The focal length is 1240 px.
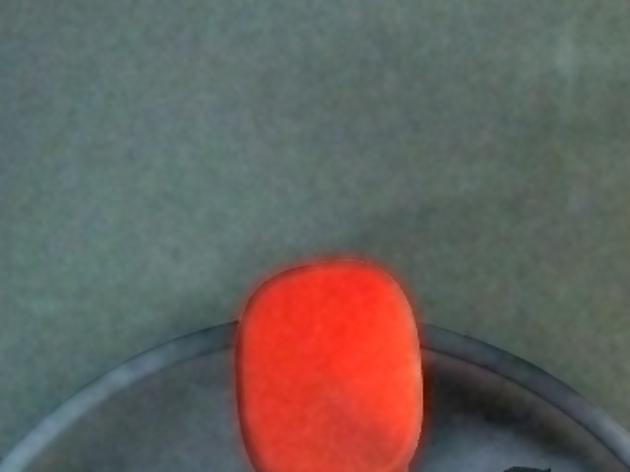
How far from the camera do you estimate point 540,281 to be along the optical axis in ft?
0.752

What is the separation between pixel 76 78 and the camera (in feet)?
0.803

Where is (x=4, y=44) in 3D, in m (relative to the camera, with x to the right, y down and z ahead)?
(-0.061, -0.038, 0.247)

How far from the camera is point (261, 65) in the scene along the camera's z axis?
241 mm

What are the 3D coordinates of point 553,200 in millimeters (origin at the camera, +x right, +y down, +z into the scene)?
(45, -7, 231)

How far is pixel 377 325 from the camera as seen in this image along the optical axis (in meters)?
0.155

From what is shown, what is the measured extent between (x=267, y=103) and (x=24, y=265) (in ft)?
0.183

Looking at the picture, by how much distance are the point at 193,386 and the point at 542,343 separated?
0.218 ft

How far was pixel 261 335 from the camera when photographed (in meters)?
0.156

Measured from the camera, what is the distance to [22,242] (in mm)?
242

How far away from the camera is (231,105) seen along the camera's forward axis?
0.240m

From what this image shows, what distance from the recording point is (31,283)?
24.1 cm

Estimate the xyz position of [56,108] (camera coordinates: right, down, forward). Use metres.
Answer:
(-0.050, -0.025, 0.244)

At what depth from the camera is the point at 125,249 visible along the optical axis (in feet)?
0.785
